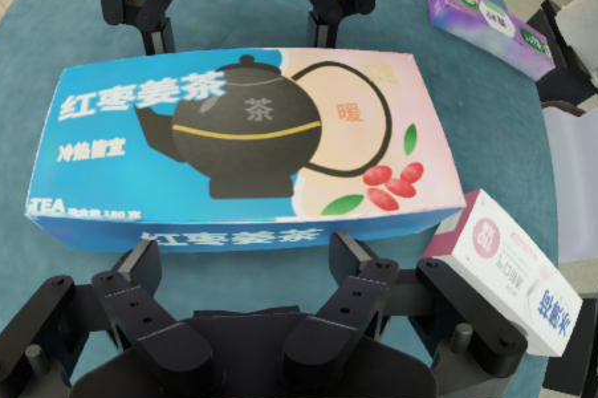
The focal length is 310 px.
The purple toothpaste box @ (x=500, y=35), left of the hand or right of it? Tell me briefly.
Should be right.
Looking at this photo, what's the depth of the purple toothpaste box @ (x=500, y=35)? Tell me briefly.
I'd say 264 mm.
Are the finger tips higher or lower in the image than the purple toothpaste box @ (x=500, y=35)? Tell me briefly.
The finger tips are lower in the image.
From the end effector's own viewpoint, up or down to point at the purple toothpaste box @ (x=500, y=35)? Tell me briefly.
Should be up.
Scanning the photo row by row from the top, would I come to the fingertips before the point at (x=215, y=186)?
No.
